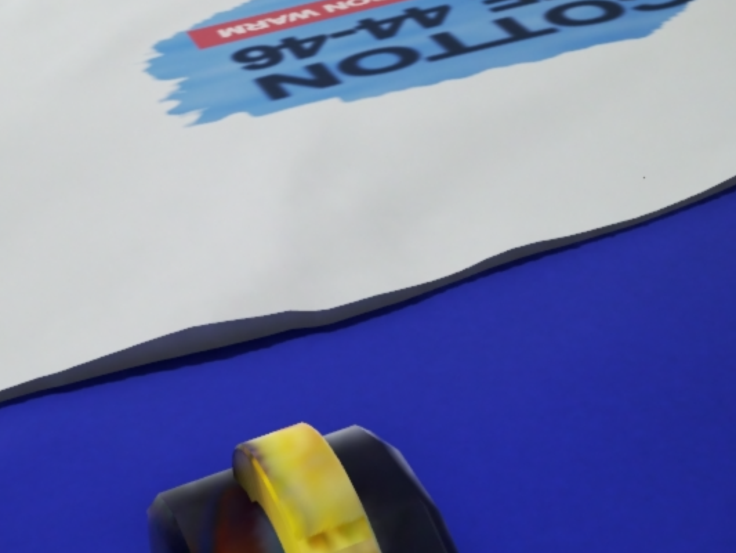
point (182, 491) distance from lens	10.5 in
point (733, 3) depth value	20.0 in
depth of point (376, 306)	14.6 in
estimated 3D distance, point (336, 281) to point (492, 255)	1.7 in
